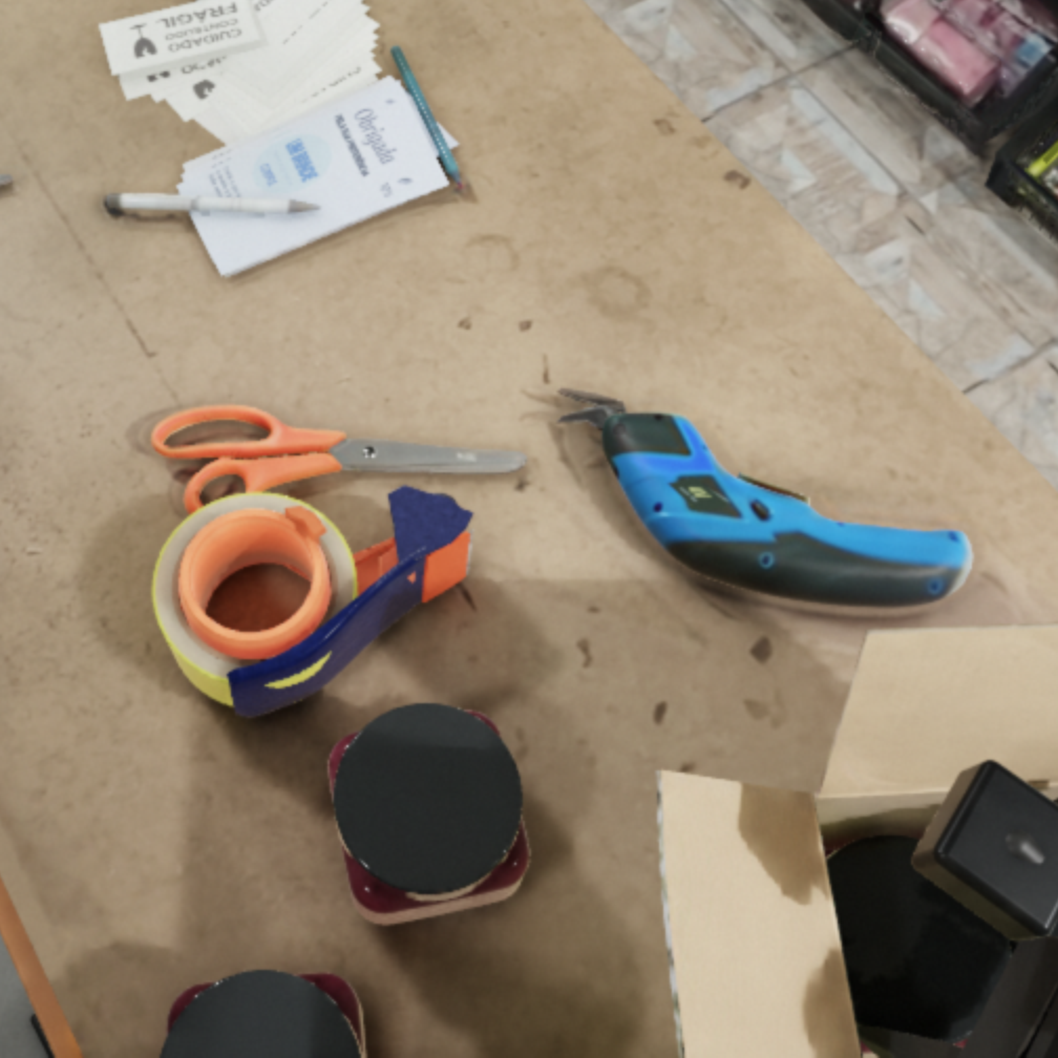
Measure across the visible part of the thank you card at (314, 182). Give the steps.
Real size ~ 16.2 cm
Opposite edges: (199, 237), (423, 132)
Size in the image = sqrt((423 - 199)**2 + (237 - 132)**2) = 247 px
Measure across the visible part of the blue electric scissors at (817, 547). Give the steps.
Real size ~ 18.4 cm
Opposite edges: (606, 459), (942, 599)
Size in the image = sqrt((942 - 606)**2 + (599 - 459)**2) = 364 px
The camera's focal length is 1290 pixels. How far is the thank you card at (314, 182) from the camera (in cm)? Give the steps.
Distance = focal length * real size / size in the image = 1290 * 16.2 / 247 = 84.6 cm
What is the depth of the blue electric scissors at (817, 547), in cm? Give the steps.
Distance = focal length * real size / size in the image = 1290 * 18.4 / 364 = 65.2 cm
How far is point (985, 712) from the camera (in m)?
0.481
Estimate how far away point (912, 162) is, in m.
2.031
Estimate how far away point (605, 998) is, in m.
0.602
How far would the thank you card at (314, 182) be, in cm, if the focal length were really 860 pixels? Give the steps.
Distance = focal length * real size / size in the image = 860 * 16.2 / 247 = 56.4 cm
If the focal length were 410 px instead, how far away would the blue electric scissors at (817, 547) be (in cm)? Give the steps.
Distance = focal length * real size / size in the image = 410 * 18.4 / 364 = 20.7 cm
